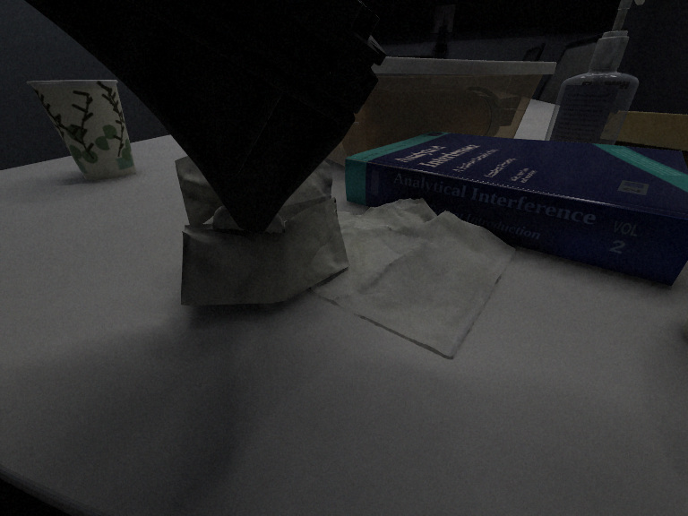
Can you tell if the white napkin near x=415, y=259 is more than 3.3 in away from the camera? Format: JSON
=> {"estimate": true}
How far away from the viewer does the point at x=431, y=192 sit? Use inches. Format: JSON
=> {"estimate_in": 9.6}
Checking: how far is the point at x=621, y=151 from the point at x=127, y=186? Use inches. Format: JSON
=> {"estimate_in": 20.8}
I want to know how far the point at x=344, y=406 is from the camera. Use inches. Format: JSON
=> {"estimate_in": 4.5}
